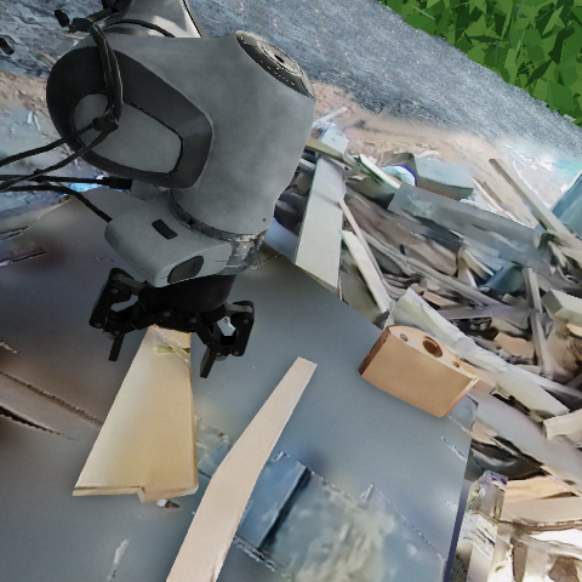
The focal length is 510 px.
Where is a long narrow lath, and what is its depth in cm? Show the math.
Pixel: (234, 489)
Opposite edges: (221, 463), (256, 479)
Apparent size = sqrt((256 - 221)^2 + (479 - 463)^2) = 38 px
Physical size ≈ 3.9 cm
Distance from the camera = focal length * physical size / apparent size = 510 * 3.9 / 38 = 52.3 cm
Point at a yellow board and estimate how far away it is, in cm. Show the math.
Pixel: (159, 421)
Opposite edges: (112, 405), (195, 443)
Apparent size = sqrt((195 - 112)^2 + (443 - 405)^2) = 91 px
Physical size ≈ 8.8 cm
Distance from the camera = focal length * physical size / apparent size = 510 * 8.8 / 91 = 49.3 cm
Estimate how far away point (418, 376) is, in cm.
69.3
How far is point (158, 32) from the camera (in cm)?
38.2
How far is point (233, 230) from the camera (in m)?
0.410
